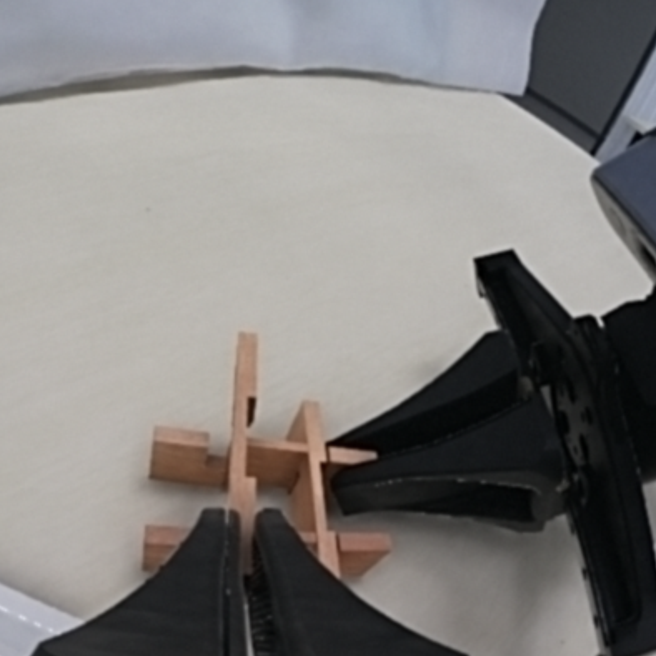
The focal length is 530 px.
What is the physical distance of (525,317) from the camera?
0.654ft

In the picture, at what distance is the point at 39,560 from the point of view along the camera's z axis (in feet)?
0.44

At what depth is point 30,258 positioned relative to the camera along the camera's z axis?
224 mm

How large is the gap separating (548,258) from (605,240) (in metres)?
0.14

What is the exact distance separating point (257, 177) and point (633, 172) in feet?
0.84

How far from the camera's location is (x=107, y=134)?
1.088 ft

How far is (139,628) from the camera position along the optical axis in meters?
0.06

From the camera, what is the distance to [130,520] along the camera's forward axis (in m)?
0.15

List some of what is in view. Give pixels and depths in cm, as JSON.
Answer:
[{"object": "notched wooden stick", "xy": [357, 551], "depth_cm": 14.7}]

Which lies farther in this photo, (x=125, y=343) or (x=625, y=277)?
(x=625, y=277)

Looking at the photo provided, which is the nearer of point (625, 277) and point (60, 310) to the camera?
point (60, 310)

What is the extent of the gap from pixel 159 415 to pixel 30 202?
0.16 m

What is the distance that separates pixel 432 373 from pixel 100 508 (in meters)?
0.16

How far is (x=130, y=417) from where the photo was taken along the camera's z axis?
0.597ft

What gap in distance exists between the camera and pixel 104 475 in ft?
0.53

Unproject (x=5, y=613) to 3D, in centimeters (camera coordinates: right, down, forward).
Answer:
(-8.6, 7.6, 10.8)

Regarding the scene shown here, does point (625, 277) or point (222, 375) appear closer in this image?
point (222, 375)

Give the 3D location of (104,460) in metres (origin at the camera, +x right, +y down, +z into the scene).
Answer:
(-0.077, 0.045, 0.166)
